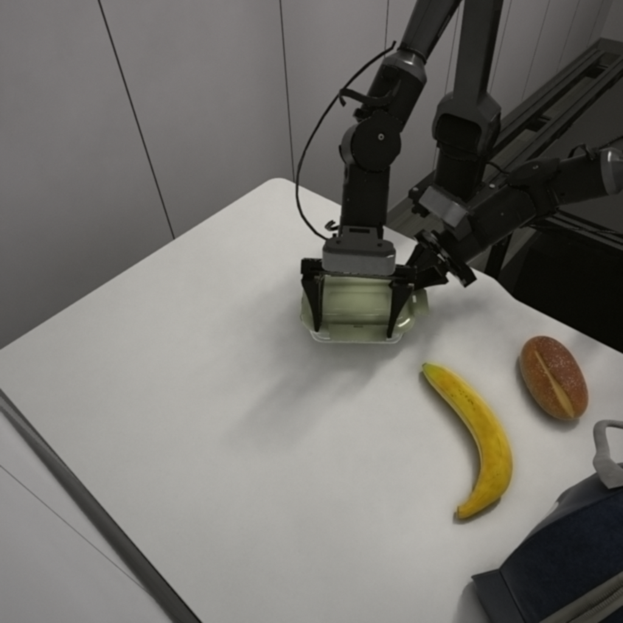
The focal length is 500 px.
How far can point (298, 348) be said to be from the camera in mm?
709

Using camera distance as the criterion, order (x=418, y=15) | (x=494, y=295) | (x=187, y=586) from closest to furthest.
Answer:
1. (x=187, y=586)
2. (x=418, y=15)
3. (x=494, y=295)

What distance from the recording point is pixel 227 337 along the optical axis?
729mm

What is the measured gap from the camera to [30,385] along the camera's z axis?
0.686m

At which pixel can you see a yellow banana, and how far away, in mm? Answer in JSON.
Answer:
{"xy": [450, 387], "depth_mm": 622}

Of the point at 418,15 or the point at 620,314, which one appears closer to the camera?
the point at 418,15

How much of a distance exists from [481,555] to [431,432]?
145mm

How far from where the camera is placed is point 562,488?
22.13 inches

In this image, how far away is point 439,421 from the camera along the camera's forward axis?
2.046ft

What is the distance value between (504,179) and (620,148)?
0.316 meters

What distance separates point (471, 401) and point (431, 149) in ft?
5.547

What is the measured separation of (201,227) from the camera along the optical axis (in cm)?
90.4

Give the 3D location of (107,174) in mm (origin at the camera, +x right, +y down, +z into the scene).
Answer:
(-411, -276, 1002)

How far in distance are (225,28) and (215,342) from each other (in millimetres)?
720

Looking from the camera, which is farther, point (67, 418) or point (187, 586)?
point (67, 418)

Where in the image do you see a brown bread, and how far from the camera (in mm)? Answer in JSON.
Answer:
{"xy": [553, 359], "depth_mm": 619}

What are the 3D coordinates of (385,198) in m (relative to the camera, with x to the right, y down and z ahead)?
(0.088, -0.134, 0.592)

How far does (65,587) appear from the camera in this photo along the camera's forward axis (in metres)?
0.199

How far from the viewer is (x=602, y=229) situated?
3.904ft
